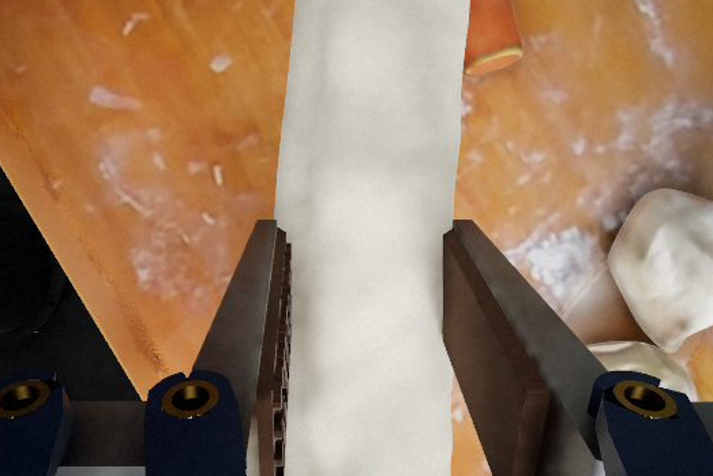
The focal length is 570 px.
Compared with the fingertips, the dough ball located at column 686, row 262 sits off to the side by seventeen centimetres right.
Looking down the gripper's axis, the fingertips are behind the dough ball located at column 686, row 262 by thirteen centimetres.
